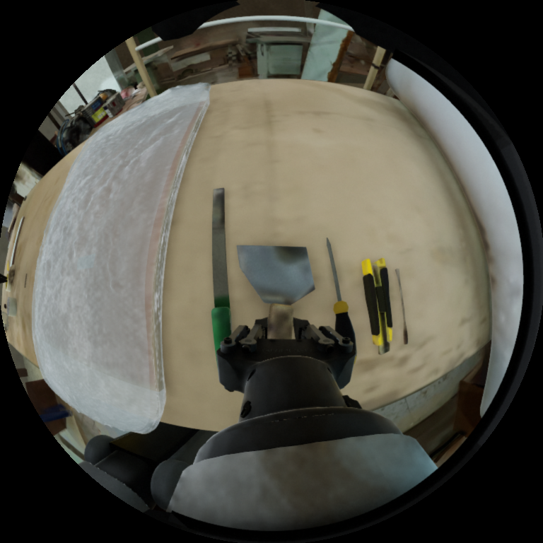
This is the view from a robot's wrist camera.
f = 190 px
dist the translucent sheet at (75, 311) to the spot at pixel (170, 453) (meters): 0.37
dist the green handled file at (222, 290) to the spot at pixel (403, 301) (meters): 0.28
dist the spot at pixel (323, 365) to the spot at pixel (339, 402) (meters): 0.03
